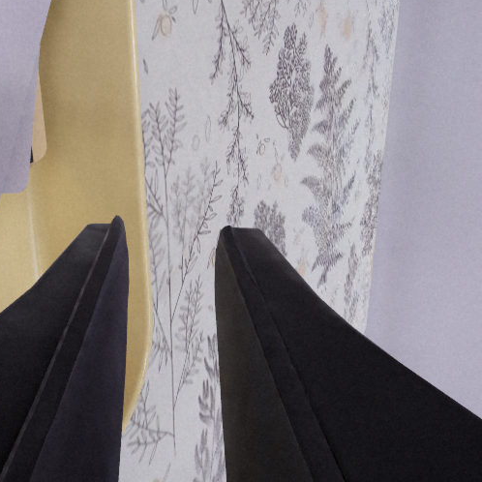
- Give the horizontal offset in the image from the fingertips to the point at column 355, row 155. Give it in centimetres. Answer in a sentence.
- Lining my fingers up with the point at column 355, row 155 takes a sideways move of 12.8 cm to the right.
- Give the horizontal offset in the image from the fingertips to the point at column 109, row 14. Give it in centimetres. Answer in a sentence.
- Lining my fingers up with the point at column 109, row 14 takes a sideways move of 1.7 cm to the left.
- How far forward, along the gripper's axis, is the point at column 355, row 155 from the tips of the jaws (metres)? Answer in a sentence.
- Depth-wise, along the approach, the point at column 355, row 155 lies in front of the fingers by 0.380 m.
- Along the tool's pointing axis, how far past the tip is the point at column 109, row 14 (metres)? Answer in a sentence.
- Along the gripper's pointing direction, the point at column 109, row 14 lies ahead of the fingertips by 0.093 m.
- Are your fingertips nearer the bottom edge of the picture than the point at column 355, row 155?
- Yes.
